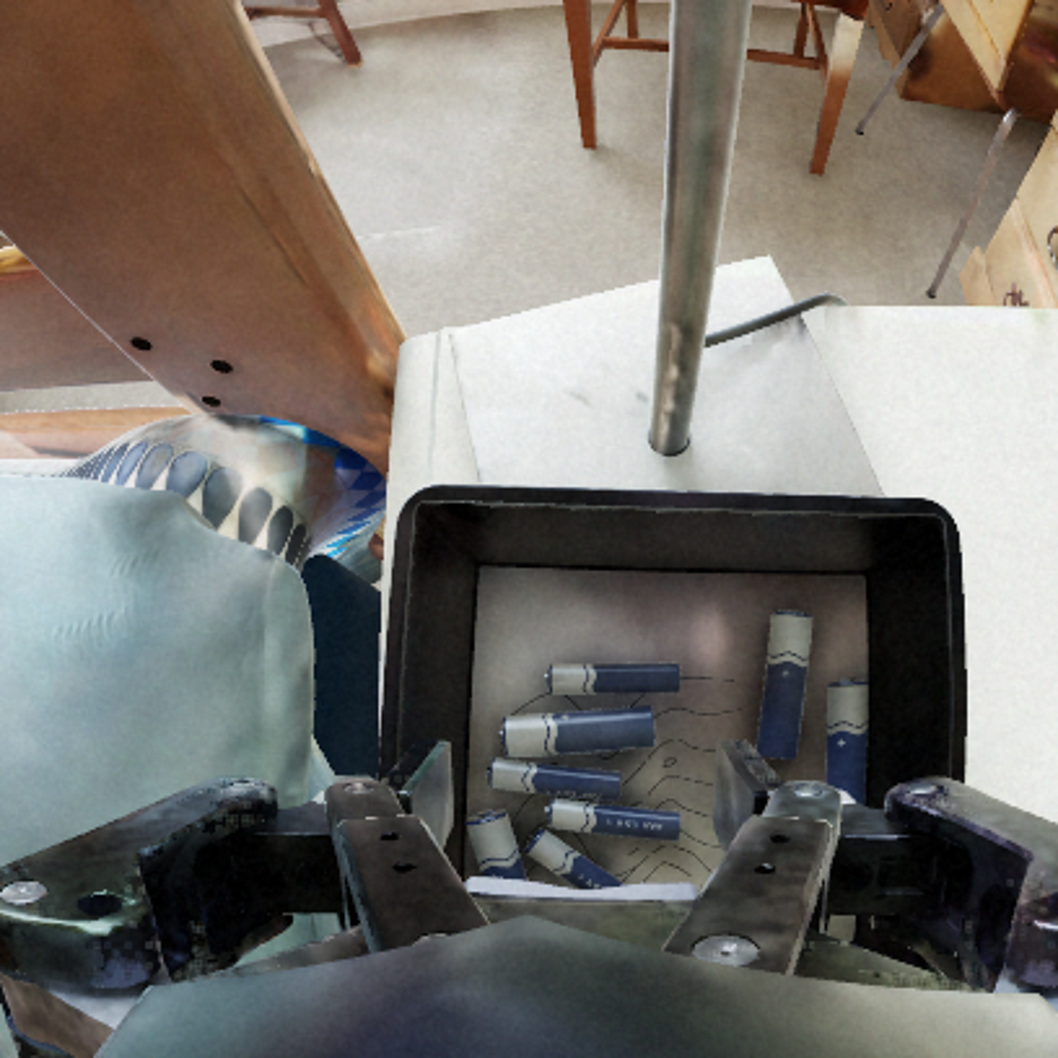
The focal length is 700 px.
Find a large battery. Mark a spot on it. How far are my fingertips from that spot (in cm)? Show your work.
Where the fingertips would meet: at (584, 779), depth ≈ 15.0 cm
Large battery: at (514, 729), depth ≈ 21.1 cm
Ahead = object depth - fingertip depth = 21.1 - 15.0 = 6.1 cm
Right of the fingertips ≈ -2.2 cm
Down from the fingertips ≈ 1.1 cm
Total distance = √(ahead² + right² + down²) = √(6.1² + (-2.2)² + 1.1²) = 6.6 cm
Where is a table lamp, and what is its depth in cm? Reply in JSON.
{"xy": [792, 429], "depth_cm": 26.7}
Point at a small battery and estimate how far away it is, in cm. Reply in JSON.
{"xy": [618, 818], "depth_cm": 20.6}
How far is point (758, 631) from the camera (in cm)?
23.1
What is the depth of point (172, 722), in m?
0.18
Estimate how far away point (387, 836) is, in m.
0.08
